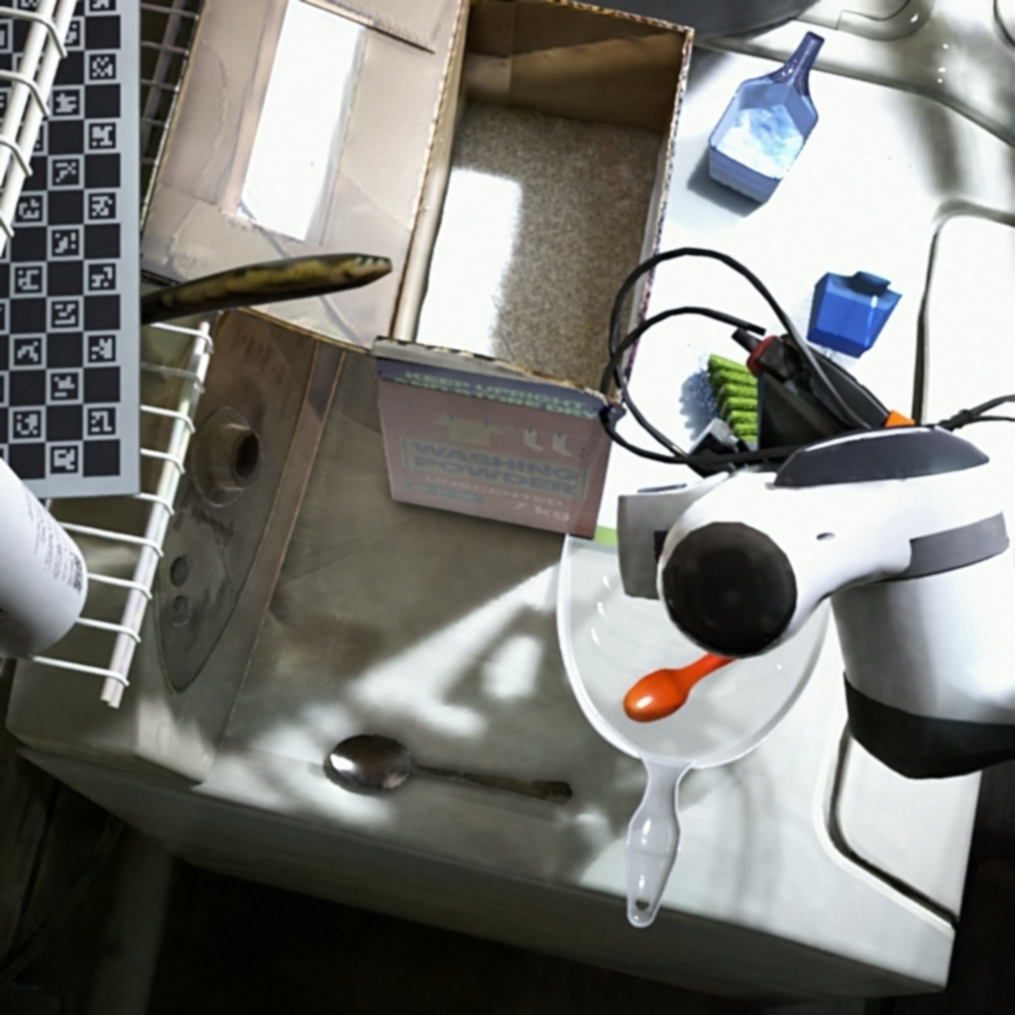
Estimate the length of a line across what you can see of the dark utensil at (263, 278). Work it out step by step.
Actual span ≈ 2.3 cm
Edge pixels: (261, 262), (268, 304)
Apparent span = √((268 - 261)² + (304 - 262)²) = 43 px
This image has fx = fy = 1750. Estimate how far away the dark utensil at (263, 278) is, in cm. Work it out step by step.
Distance from the camera = focal length · actual span / apparent span = 1750 · 2.3 / 43 = 93.6 cm
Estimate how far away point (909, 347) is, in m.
1.39
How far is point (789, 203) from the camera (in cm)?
138.7
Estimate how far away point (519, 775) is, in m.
1.25
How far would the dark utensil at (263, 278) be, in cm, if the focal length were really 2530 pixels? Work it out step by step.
Distance from the camera = focal length · actual span / apparent span = 2530 · 2.3 / 43 = 135.3 cm
